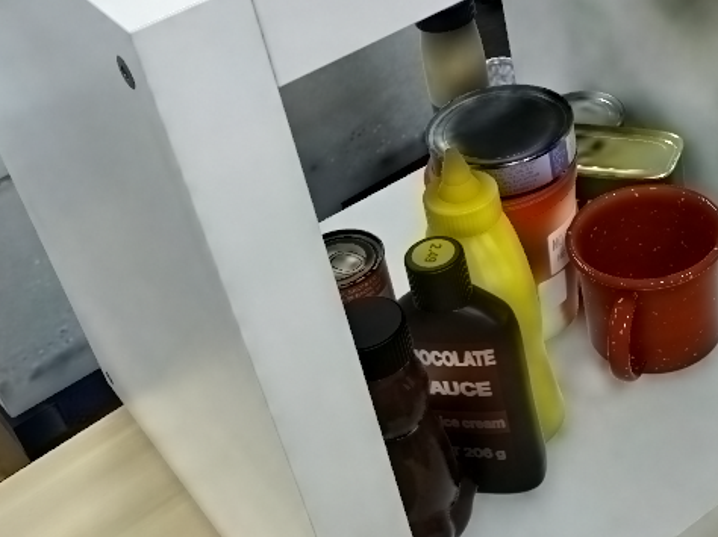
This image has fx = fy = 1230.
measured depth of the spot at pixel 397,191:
36.4 inches
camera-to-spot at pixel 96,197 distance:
21.2 inches
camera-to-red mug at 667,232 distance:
29.2 inches
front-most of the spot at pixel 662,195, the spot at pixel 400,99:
the spot at pixel 662,195
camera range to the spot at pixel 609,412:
27.7 inches
